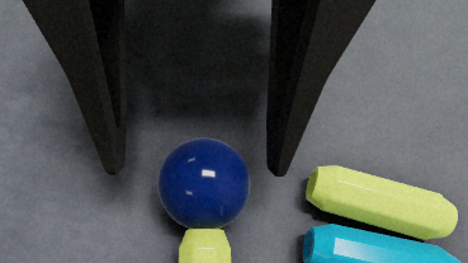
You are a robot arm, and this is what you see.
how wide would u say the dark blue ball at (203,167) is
about 32 mm

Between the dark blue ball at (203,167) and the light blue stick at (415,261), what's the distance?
about 78 mm

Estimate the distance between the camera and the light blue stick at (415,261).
about 105 mm

